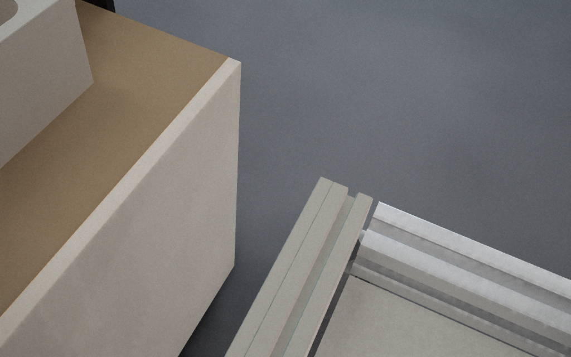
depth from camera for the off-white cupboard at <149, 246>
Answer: 0.52 metres
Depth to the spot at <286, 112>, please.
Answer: 1.14 metres
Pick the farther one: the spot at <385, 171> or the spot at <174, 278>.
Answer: The spot at <385, 171>
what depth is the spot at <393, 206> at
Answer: 1.01 metres
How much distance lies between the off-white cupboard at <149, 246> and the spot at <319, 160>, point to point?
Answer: 0.59 metres
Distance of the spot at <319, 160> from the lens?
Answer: 1.07 metres
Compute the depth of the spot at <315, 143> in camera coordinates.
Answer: 1.09 metres
